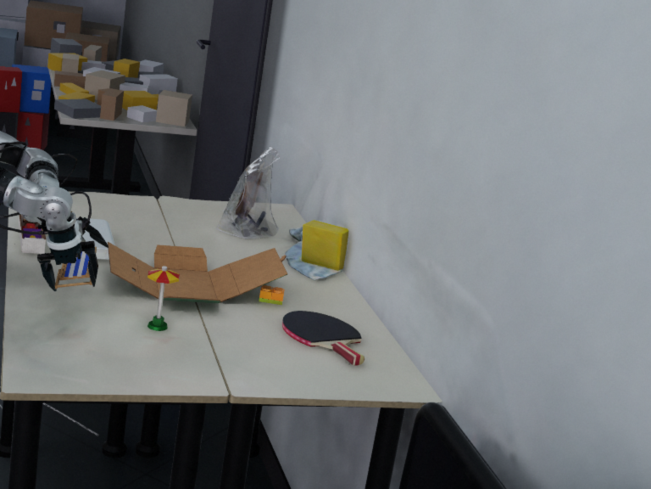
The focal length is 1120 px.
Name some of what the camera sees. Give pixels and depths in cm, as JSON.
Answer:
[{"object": "clear plastic bag", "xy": [249, 208], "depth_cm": 290.0}, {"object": "yellow block", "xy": [332, 252], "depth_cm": 280.2}, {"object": "light blue cloth", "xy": [297, 233], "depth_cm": 296.1}, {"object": "cardboard packaging", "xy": [178, 260], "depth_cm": 267.3}]

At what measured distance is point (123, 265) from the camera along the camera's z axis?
8.236 ft

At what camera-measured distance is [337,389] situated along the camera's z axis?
2185mm

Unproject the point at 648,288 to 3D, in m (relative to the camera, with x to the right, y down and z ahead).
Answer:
(0.452, 0.061, 1.564)

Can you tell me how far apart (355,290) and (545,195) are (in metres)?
0.924

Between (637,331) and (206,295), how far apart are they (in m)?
1.183

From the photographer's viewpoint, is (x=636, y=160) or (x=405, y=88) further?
(x=405, y=88)

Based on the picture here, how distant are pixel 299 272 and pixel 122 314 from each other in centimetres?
55.2

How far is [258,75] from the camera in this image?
12.339 ft

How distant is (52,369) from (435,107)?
0.932m

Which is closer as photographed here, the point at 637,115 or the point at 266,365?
the point at 637,115

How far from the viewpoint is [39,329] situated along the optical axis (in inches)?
87.65

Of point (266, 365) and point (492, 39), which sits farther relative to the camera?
point (266, 365)

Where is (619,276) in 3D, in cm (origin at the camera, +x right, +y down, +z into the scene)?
(42.9, 4.6, 163.7)

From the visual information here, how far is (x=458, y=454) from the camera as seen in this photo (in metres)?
1.866

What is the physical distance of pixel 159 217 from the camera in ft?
9.858

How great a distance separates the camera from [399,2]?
2.561 meters

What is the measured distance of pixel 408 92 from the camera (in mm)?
2474
